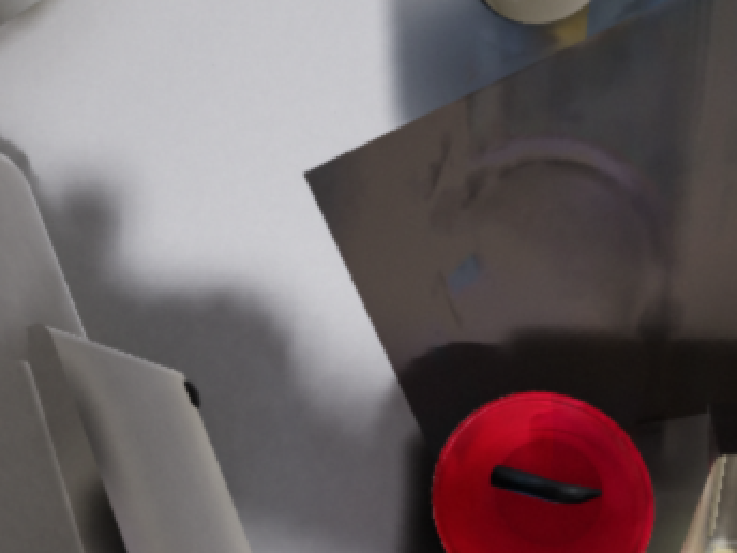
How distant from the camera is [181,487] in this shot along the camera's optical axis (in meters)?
0.356

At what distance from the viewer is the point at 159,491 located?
1.098 ft

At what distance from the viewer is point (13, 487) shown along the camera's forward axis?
274 millimetres

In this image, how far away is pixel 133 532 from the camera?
300 millimetres

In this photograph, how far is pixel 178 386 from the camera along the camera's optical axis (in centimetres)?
40.8

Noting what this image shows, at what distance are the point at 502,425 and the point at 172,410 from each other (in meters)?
0.150

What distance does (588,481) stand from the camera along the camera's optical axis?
0.368 m

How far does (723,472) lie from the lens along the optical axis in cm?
23.1

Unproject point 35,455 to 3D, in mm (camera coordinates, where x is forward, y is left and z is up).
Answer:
(293, 115, -62)

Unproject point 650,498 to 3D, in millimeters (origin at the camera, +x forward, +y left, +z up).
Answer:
(296, -98, -77)

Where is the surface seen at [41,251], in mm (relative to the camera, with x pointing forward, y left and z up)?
(363, 137, 10)

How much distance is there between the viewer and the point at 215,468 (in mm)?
402

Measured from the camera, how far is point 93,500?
0.973ft
